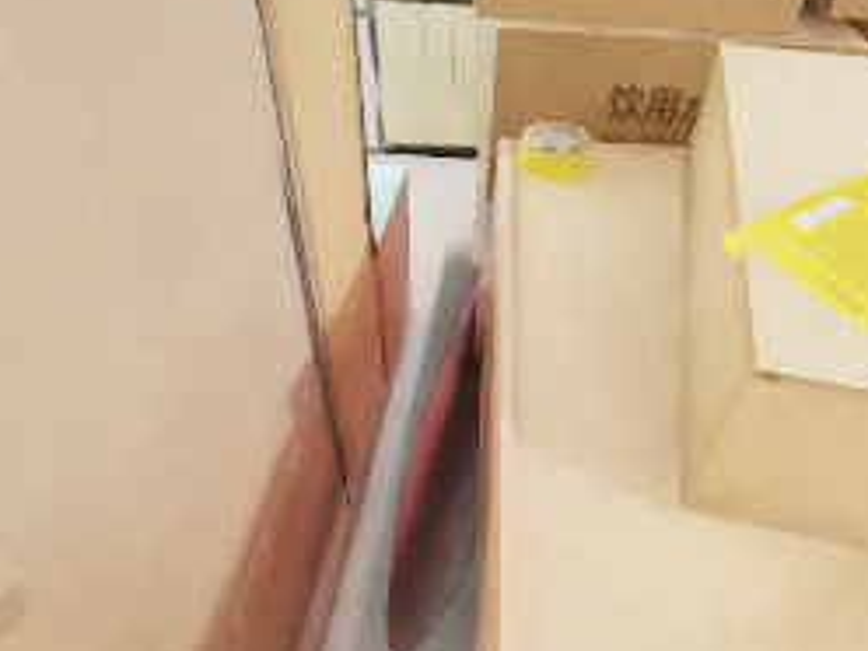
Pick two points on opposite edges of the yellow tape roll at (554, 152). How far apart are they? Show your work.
Physical size ≈ 10.9 cm
Opposite edges: (521, 150), (590, 150)
Size in the image = 590 - 521 = 69 px
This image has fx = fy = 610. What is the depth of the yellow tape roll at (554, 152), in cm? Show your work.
Depth = focal length · physical size / size in the image = 610 · 10.9 / 69 = 96.4 cm
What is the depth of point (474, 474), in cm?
137.3
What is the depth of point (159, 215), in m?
0.489
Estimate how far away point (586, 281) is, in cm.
79.7
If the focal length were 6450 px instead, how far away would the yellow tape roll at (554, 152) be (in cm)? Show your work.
Depth = focal length · physical size / size in the image = 6450 · 10.9 / 69 = 1018.9 cm
